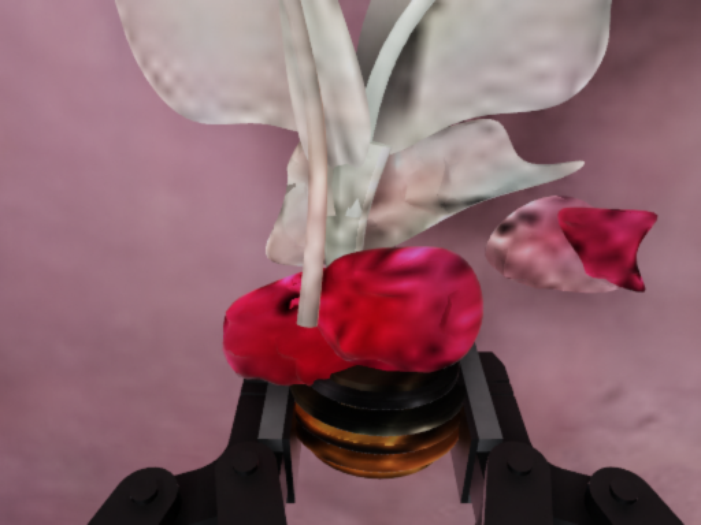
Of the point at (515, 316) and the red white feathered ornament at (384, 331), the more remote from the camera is the point at (515, 316).
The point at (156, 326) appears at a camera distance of 9 in.
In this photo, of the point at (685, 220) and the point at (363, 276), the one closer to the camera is the point at (363, 276).
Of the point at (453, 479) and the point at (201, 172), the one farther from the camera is the point at (453, 479).
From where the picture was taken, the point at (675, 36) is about 7 in away.
